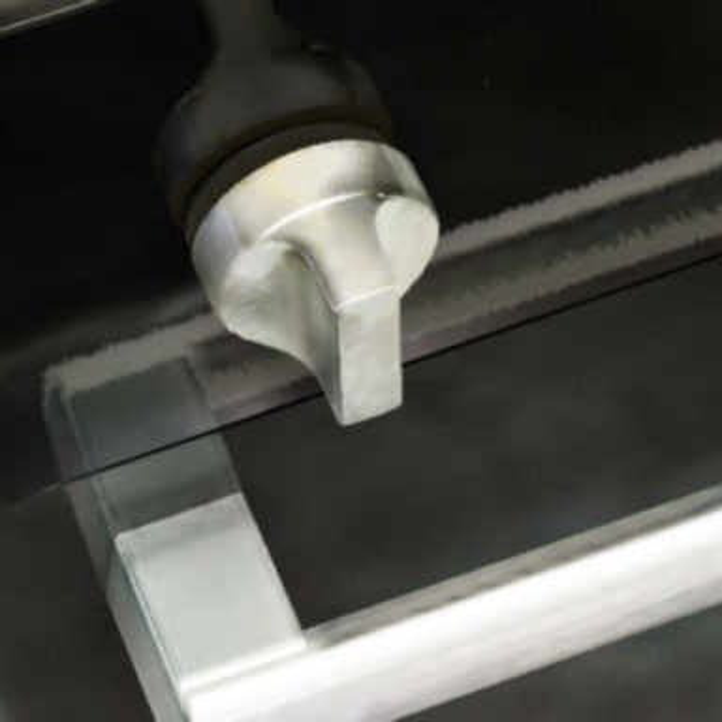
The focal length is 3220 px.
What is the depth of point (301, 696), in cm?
56.7
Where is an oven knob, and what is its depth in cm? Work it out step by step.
Position in the image: (296, 205)
Endpoints: (263, 139), (397, 405)
Apparent size = sqrt((397 - 263)**2 + (405 - 139)**2) = 298 px
Physical size ~ 4.7 cm
Depth = focal length * physical size / apparent size = 3220 * 4.7 / 298 = 50.8 cm
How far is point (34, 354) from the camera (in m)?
0.519
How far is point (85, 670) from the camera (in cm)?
61.8
